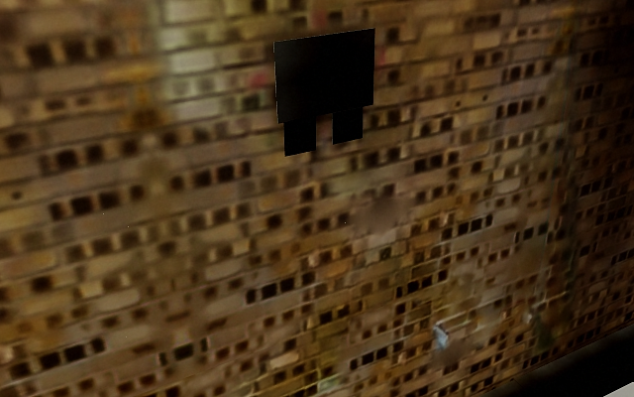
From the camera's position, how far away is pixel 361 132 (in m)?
1.730

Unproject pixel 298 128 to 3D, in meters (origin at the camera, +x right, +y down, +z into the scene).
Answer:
(-0.051, -0.194, 1.624)

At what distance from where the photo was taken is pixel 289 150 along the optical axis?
163.9 centimetres

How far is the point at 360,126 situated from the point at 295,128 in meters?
0.212

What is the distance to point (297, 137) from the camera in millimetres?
1634

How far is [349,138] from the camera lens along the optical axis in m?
1.718

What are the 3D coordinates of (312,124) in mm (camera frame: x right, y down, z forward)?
(-13, -207, 1640)

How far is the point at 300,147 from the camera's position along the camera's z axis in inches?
65.03

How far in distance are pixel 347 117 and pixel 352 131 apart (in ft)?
0.160

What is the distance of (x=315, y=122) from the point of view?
1642 mm

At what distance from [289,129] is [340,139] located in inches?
6.75

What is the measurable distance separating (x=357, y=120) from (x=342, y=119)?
2.02 inches

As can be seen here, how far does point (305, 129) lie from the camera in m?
1.636

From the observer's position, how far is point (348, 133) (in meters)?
1.710

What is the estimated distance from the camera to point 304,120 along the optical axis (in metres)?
1.622

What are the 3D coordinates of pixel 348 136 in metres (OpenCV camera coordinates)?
(0.091, -0.181, 1.714)
